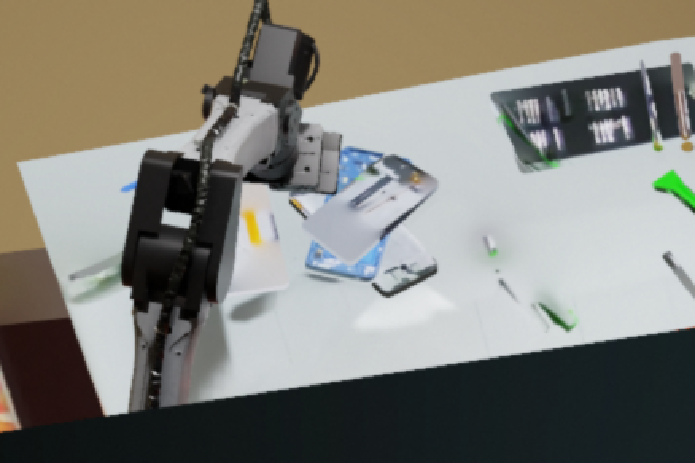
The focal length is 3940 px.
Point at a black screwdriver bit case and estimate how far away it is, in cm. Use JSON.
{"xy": [614, 121], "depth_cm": 412.8}
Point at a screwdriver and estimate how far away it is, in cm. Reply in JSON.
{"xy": [676, 62], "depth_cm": 416.5}
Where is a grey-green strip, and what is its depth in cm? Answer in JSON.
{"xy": [96, 280], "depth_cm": 400.7}
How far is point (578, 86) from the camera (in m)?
4.163
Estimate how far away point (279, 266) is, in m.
4.021
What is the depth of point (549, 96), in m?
4.155
